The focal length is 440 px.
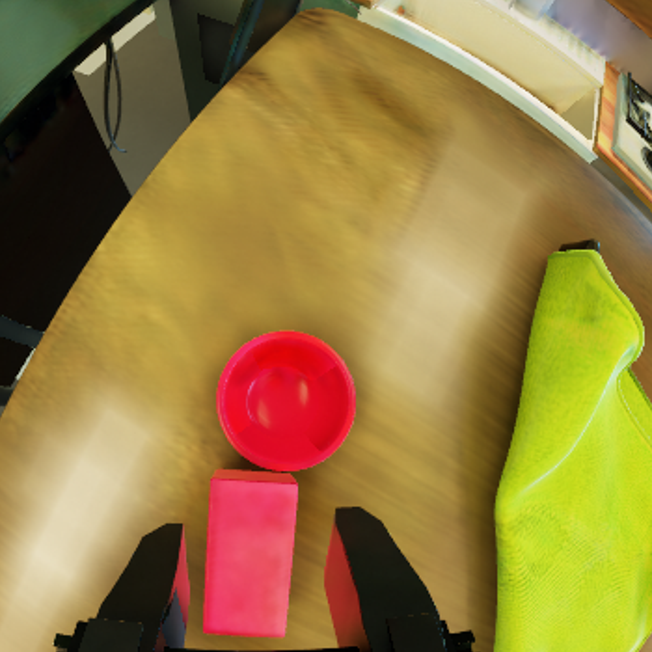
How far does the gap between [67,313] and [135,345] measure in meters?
0.034

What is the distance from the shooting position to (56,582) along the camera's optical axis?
0.135 metres

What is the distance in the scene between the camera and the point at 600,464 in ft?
0.574

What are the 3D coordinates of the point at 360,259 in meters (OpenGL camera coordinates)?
(0.015, 0.028, -0.187)

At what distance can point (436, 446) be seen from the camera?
0.176 meters

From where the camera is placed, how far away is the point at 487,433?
7.15 inches

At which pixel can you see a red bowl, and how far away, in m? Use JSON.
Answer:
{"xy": [272, 399], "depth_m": 0.165}

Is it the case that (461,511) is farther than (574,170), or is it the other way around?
(574,170)

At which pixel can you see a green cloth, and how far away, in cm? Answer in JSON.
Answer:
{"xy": [565, 544], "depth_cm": 16.9}

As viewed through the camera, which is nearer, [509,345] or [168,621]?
[168,621]

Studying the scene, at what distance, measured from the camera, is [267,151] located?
7.51 inches

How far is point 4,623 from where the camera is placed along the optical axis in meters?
0.124

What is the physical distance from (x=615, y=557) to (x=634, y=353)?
0.120 meters

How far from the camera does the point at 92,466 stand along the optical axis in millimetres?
149

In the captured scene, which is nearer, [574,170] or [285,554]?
[285,554]

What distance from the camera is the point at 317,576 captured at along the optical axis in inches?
6.16

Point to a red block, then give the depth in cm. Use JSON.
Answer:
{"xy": [243, 608], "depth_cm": 12.5}

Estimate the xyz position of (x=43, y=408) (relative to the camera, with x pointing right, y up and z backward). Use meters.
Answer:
(-0.116, -0.032, -0.150)

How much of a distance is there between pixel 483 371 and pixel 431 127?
0.413 feet

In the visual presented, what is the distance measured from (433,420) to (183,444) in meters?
0.103
